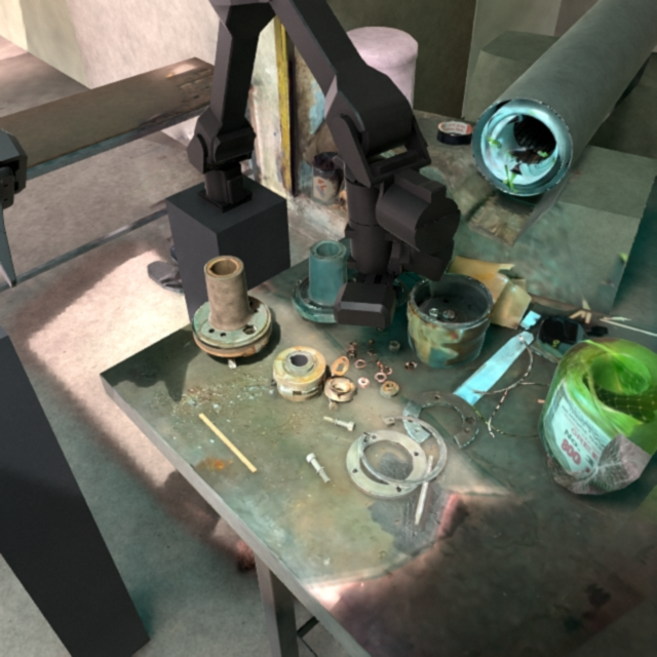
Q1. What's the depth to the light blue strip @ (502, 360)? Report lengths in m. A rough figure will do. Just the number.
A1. 0.77

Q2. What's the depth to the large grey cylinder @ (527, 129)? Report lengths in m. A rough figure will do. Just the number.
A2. 0.92

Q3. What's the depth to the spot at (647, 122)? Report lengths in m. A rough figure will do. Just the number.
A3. 1.05

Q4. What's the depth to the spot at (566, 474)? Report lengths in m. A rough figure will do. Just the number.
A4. 0.64

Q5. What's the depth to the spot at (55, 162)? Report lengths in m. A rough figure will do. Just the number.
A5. 2.02

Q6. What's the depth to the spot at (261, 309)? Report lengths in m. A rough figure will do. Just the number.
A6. 0.77

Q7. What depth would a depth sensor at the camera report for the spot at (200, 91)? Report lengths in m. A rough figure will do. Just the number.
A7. 2.38

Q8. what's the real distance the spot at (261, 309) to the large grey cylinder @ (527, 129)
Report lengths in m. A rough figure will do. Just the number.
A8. 0.46

